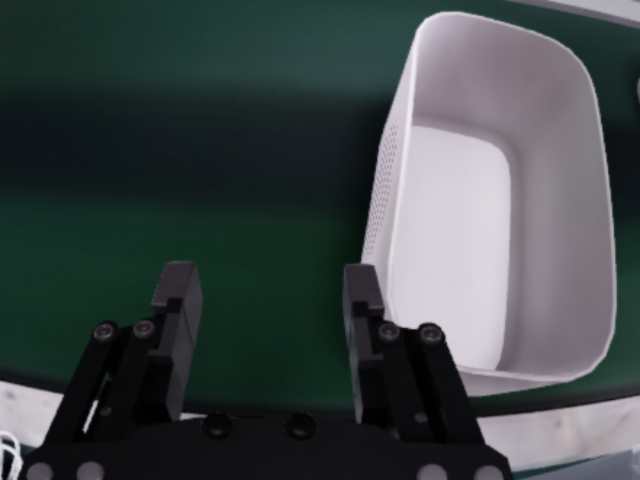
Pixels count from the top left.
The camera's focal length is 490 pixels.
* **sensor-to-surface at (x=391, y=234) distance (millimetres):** 212
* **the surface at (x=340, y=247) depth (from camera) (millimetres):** 329
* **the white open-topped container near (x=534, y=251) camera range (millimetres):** 307
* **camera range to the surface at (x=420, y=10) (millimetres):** 417
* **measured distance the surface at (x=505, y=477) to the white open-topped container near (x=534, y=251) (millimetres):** 256
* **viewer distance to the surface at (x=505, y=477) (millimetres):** 77
